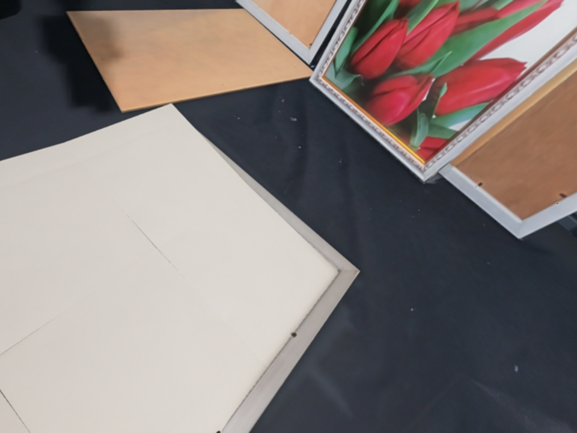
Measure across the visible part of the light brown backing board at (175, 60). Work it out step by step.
True span ≈ 44.8 cm
Edges: (93, 62), (299, 59)
Span in pixels = sqrt((299 - 93)^2 + (62 - 59)^2) = 206 px
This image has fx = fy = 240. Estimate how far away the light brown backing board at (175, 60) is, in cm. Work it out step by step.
Distance = focal length * true span / span in pixels = 240 * 44.8 / 206 = 52.2 cm
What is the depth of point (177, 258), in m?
0.267
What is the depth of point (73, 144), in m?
0.282
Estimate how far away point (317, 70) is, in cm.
53.6
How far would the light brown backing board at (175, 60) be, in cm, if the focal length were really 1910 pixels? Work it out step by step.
Distance = focal length * true span / span in pixels = 1910 * 44.8 / 206 = 415.4 cm
